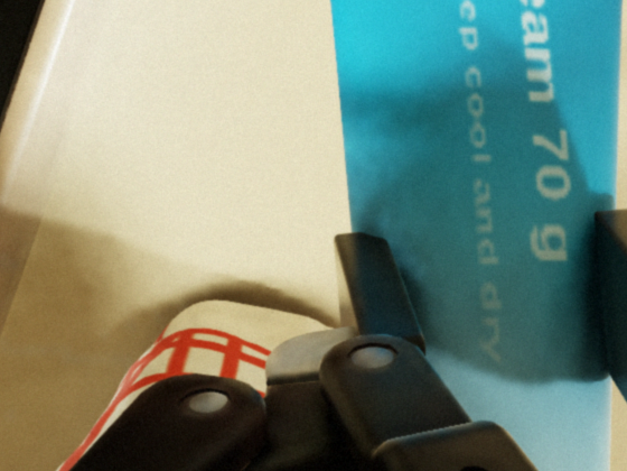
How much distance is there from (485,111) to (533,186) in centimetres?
1.3

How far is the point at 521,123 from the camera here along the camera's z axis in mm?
164

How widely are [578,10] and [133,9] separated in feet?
1.038

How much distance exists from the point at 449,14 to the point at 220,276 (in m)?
0.329

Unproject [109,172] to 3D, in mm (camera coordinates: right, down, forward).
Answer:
(-86, -27, 475)

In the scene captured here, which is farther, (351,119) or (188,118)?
(188,118)

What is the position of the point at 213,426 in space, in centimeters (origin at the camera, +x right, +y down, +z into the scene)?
(-1.0, 1.9, 11.3)

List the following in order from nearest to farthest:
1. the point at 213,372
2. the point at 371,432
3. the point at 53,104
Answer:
the point at 371,432
the point at 213,372
the point at 53,104

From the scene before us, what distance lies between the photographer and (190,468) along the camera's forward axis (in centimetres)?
10.7

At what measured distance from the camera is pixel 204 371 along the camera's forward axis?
1.269ft

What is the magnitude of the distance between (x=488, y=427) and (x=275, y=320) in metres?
0.358

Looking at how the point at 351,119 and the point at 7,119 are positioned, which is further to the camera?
the point at 7,119

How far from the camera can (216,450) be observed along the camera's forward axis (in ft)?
0.361

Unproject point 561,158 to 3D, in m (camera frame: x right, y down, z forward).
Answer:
(0.035, -0.011, 0.164)

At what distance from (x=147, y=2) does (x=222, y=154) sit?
69mm

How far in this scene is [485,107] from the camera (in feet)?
0.536

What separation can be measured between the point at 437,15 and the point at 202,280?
13.02 inches

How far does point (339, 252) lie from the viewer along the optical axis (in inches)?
6.26

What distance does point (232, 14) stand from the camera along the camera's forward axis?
46.3 cm

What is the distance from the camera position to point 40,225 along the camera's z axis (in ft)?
1.569

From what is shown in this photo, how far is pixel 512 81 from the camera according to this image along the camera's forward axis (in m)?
0.165

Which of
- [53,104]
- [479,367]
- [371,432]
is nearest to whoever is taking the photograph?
[371,432]

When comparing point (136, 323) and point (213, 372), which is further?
point (136, 323)
